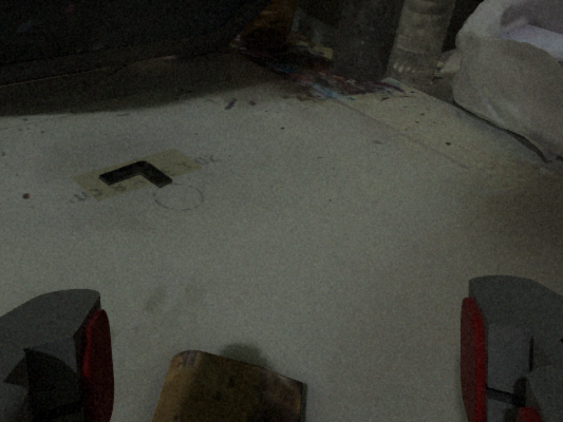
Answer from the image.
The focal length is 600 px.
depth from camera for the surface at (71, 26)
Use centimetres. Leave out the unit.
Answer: 52.9
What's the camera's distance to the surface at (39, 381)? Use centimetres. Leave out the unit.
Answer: 13.7
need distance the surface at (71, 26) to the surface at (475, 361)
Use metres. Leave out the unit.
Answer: 0.490
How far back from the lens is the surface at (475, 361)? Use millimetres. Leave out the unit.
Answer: 142
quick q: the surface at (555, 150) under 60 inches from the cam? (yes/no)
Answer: Yes
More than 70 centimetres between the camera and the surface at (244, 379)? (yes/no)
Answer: No
